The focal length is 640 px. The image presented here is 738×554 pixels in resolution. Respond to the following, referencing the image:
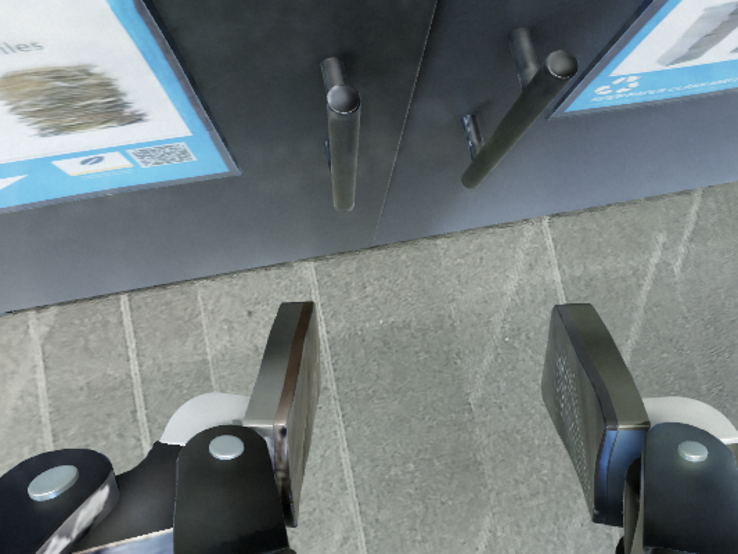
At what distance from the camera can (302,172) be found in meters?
0.395

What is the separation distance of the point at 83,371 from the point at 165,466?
75.3cm

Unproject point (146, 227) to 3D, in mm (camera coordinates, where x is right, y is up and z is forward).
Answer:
(-158, 35, 457)

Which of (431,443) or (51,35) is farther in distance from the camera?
(431,443)

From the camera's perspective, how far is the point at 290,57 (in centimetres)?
24.6

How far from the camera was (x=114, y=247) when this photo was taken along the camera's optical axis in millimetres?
497

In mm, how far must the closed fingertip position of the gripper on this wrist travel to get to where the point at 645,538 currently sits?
65

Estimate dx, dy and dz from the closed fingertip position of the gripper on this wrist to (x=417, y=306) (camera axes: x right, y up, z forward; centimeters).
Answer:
(4.8, -2.5, 67.1)

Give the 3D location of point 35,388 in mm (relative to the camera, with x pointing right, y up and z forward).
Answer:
(-392, -131, 763)

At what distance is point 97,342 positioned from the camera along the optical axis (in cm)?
77.4

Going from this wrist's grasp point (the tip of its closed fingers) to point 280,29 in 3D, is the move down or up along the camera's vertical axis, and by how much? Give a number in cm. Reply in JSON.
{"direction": "up", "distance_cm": 9.9}

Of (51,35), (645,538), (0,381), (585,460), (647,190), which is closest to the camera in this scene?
(645,538)

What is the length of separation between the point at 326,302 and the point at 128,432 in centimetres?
27.9

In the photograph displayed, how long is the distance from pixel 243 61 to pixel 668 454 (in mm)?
211

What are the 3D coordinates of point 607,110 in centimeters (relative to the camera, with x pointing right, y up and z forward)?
(14.4, 10.1, 37.7)

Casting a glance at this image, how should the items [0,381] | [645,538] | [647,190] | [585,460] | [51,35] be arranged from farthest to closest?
[0,381]
[647,190]
[51,35]
[585,460]
[645,538]

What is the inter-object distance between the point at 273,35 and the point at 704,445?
19.7 centimetres

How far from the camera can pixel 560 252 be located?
32.34 inches

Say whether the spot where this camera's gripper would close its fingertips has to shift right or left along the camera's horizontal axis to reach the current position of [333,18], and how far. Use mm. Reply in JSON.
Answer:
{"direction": "left", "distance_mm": 26}

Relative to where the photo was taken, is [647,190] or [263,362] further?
[647,190]

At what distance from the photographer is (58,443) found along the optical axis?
0.757m

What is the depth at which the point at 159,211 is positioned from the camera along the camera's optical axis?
0.422 meters

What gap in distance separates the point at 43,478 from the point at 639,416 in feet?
0.261

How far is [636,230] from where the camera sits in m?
0.831

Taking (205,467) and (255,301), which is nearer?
(205,467)

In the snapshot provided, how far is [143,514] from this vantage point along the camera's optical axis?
0.266 feet

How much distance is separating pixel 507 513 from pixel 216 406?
2.472 feet
